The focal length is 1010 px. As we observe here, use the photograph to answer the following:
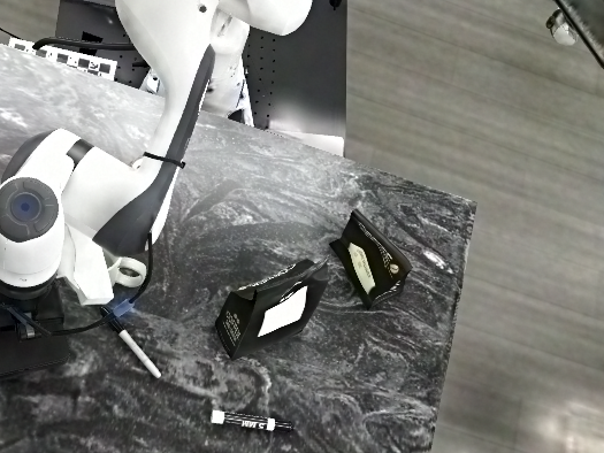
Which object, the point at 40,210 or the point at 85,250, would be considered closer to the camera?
the point at 40,210

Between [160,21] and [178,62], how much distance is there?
48 mm

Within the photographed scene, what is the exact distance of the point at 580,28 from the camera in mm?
1352

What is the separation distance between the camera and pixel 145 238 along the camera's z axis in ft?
3.754

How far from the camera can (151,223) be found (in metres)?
1.137

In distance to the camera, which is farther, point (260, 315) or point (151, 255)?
point (260, 315)

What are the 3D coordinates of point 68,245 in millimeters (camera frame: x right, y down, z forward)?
(-290, 23, 1240)

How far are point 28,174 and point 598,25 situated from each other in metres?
0.750

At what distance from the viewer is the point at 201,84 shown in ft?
3.749

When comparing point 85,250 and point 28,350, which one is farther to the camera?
point 28,350

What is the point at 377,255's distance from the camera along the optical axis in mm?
1525

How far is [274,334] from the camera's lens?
1.456 meters

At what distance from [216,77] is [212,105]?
0.267 ft

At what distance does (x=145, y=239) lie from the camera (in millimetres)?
1146

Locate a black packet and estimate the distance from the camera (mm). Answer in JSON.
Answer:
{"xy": [254, 315], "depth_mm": 1368}

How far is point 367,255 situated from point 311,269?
20.7 centimetres

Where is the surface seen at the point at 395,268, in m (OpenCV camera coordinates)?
(0.135, 0.062, 1.482)

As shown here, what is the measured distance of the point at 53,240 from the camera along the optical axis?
1.083 meters
